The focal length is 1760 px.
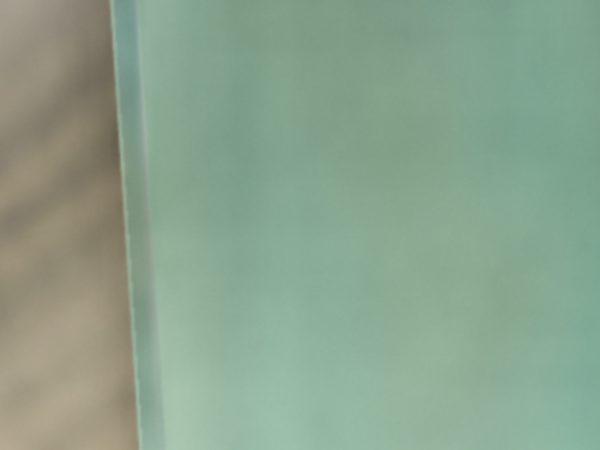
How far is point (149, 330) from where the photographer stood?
8.4 cm

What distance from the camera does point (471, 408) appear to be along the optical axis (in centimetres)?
8.5

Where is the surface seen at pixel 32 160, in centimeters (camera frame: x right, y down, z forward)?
(-1.7, -0.4, 11.2)

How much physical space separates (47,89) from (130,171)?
0.03 metres

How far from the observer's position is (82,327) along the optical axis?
0.12 m

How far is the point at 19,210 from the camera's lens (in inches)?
4.44

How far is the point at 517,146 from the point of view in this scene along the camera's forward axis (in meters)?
0.08

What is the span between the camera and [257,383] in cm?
8.5

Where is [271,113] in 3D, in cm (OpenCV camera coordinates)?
(-0.1, -0.5, 8.1)

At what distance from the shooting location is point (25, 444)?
4.61 inches

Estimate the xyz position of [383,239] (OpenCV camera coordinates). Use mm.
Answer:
(4, 1, 83)

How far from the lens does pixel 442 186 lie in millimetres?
82

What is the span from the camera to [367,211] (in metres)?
0.08

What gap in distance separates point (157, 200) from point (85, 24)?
0.098ft

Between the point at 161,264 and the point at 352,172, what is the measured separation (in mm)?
10
